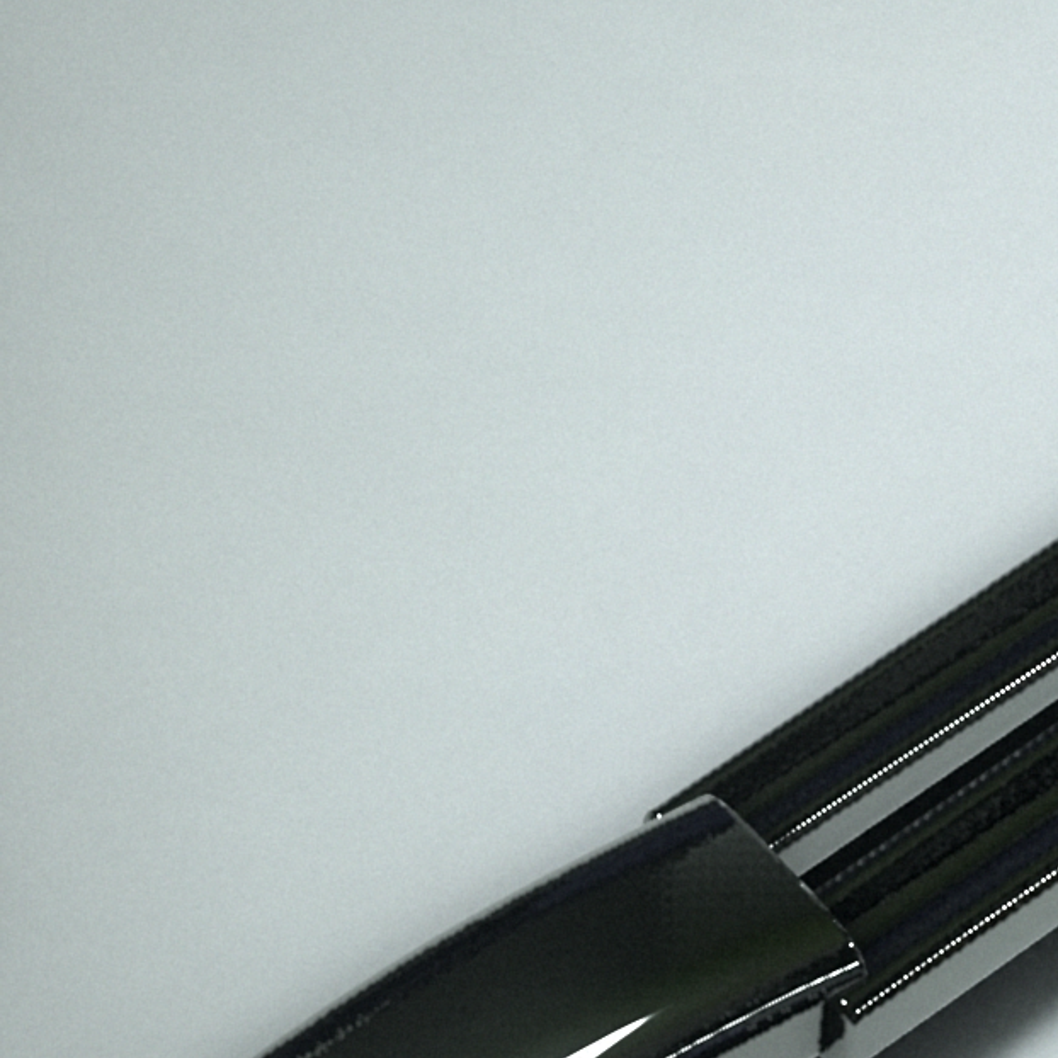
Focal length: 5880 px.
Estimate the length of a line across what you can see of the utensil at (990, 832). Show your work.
Actual size ≈ 3.3 cm
Edges: (874, 660), (1054, 927)
Apparent size = √((1054 - 874)² + (927 - 660)²) = 322 px
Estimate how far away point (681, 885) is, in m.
0.556
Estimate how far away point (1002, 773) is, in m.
0.572
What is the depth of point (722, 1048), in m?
0.547
